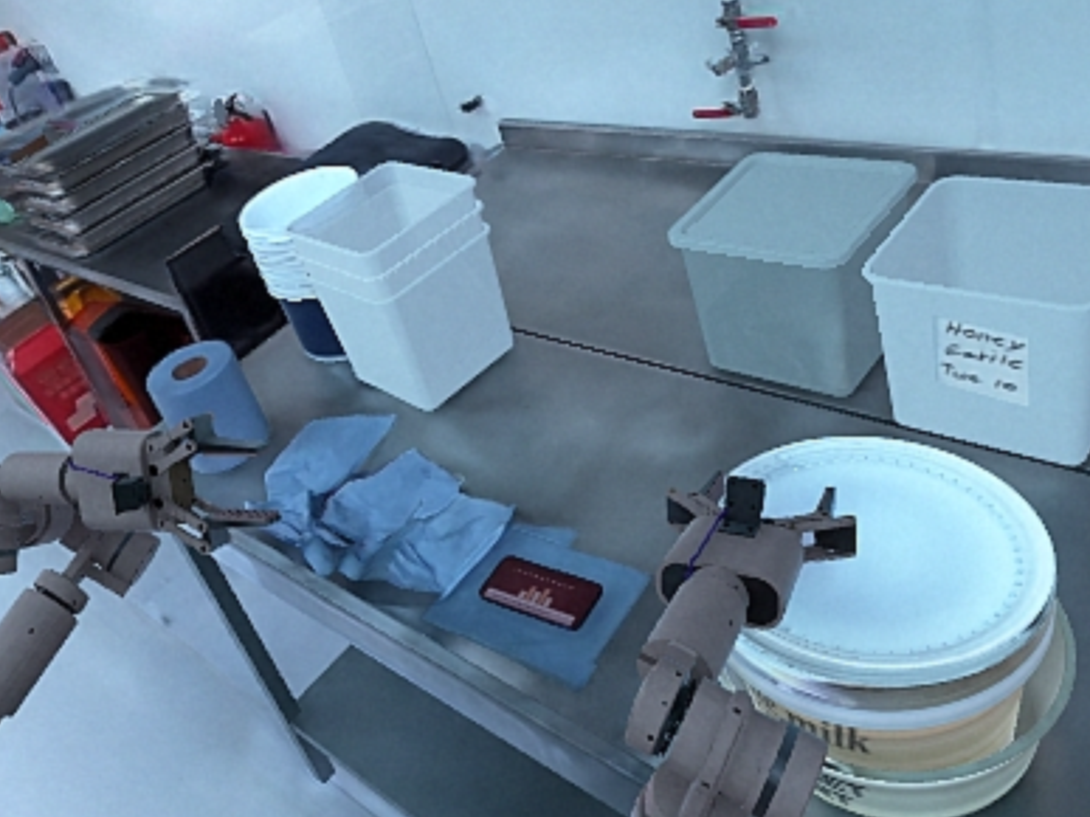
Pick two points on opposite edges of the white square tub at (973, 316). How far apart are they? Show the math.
Actual size: about 32.2 cm
Edge pixels: (979, 444), (1021, 180)
Apparent size = sqrt((1021 - 979)^2 + (444 - 180)^2) = 267 px
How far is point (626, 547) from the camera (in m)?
1.284
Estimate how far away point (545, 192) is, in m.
2.161
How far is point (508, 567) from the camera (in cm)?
130.6
